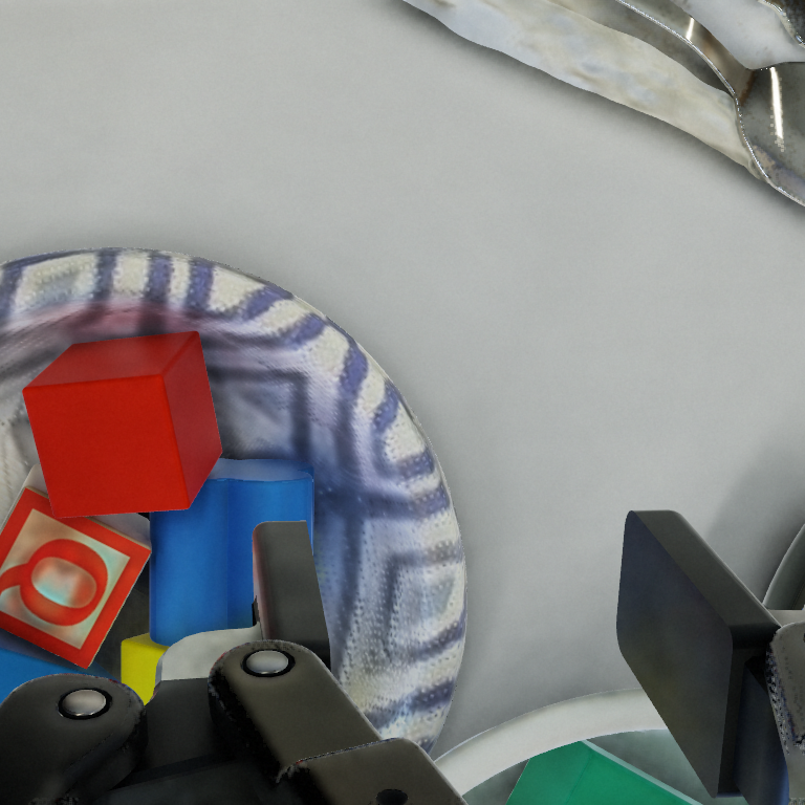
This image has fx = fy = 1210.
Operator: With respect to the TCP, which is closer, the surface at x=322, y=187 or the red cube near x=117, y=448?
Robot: the red cube near x=117, y=448
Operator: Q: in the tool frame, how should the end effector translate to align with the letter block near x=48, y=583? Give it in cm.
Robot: left: 7.0 cm; down: 3.9 cm
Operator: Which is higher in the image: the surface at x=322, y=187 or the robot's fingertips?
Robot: the surface at x=322, y=187
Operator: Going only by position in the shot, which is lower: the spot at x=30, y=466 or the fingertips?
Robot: the fingertips
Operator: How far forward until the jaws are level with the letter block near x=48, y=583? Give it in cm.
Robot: 7.8 cm
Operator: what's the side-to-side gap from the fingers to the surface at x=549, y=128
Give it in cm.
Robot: right: 4.5 cm
